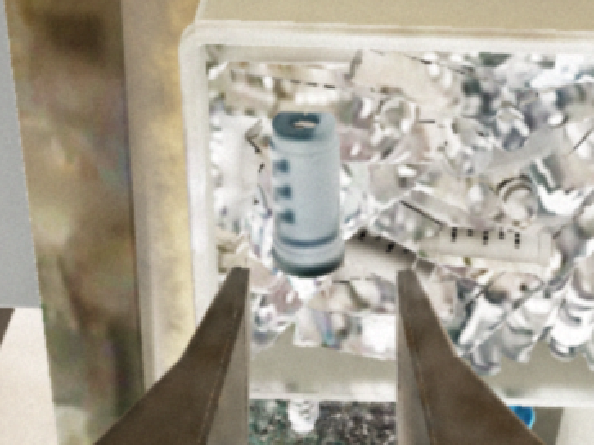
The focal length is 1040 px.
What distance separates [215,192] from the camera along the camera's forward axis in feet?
0.67

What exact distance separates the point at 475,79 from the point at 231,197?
5.4cm

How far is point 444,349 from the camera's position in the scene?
140 mm

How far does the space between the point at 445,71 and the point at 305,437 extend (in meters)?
0.13

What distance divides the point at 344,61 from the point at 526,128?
0.04 meters

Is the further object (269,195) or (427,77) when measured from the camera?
(269,195)

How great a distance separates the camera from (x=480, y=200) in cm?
20.1

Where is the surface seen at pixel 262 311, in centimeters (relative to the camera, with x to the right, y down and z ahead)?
(-0.7, 1.9, 22.2)

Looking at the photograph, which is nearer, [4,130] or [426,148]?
[426,148]

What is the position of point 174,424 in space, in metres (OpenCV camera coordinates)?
(-0.015, 0.024, 0.126)

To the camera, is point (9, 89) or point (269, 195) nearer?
point (269, 195)

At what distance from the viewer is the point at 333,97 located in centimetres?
18.6

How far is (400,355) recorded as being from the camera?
0.15m

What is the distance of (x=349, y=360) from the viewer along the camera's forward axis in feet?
0.74

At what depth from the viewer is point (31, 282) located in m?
0.63

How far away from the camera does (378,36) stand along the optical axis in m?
0.17

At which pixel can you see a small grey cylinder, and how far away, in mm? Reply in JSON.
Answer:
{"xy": [308, 247], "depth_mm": 192}
